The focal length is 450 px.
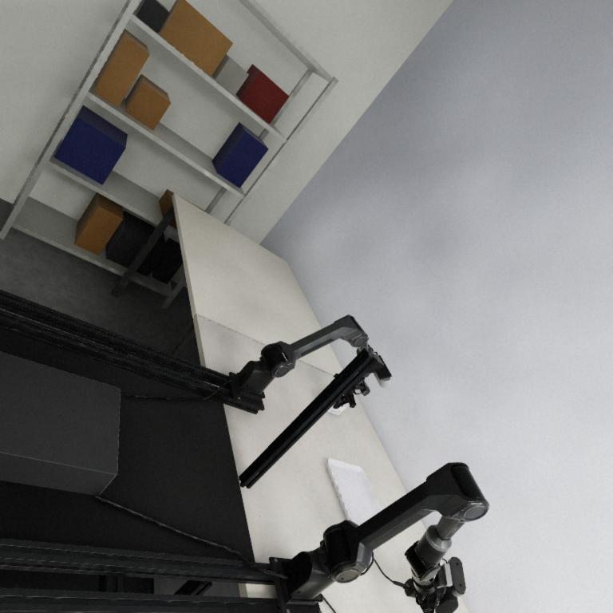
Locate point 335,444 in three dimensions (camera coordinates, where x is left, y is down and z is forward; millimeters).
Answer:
(-106, 503, 1649)

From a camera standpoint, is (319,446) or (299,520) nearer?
(299,520)

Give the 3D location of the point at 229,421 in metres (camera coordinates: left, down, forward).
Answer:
(0.227, 0.340, 1.331)

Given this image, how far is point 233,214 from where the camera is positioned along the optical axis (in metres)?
2.81

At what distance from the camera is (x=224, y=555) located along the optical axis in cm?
96.4

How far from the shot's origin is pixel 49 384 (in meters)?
0.91

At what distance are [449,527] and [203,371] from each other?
801 mm

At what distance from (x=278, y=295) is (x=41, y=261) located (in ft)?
4.51

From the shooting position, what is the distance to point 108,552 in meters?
0.78

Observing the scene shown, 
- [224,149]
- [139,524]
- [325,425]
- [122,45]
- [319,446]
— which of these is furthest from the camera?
[224,149]

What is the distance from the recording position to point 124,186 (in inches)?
109.21

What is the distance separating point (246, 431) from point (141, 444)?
373 mm

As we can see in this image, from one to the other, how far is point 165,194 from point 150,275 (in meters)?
0.55

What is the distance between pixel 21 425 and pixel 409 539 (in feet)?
4.05

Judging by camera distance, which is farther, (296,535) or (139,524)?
(296,535)

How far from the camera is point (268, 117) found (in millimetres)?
2637

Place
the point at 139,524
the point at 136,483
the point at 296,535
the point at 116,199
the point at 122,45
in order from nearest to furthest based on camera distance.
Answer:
the point at 139,524, the point at 136,483, the point at 296,535, the point at 122,45, the point at 116,199

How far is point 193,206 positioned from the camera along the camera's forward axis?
263.6 centimetres

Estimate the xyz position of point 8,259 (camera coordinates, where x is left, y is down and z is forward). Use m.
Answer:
(1.581, -0.252, 2.395)

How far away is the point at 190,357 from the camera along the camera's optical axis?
9.307ft

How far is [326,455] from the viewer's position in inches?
60.92

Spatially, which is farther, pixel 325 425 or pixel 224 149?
pixel 224 149

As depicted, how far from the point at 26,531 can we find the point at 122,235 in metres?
2.29
